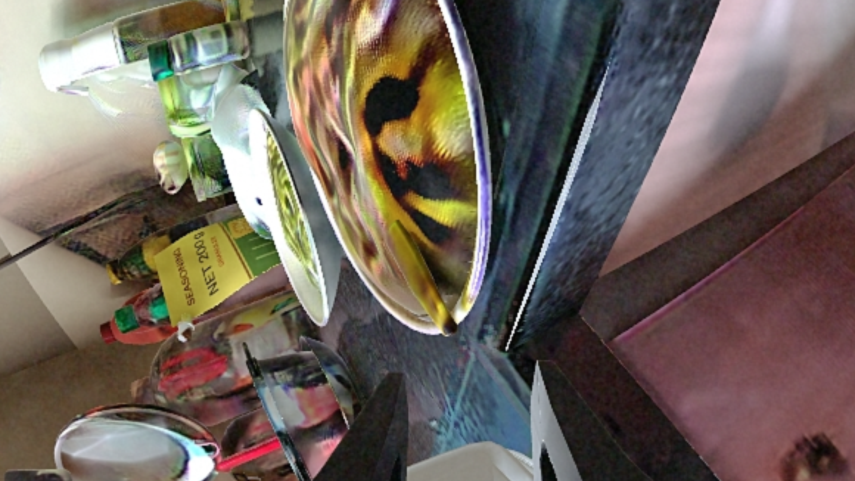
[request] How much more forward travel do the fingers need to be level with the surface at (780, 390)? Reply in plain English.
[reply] Approx. 0.073 m.
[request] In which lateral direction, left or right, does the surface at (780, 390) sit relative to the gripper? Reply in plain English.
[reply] That's right.
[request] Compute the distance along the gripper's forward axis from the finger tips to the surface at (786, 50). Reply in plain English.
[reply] About 0.137 m.
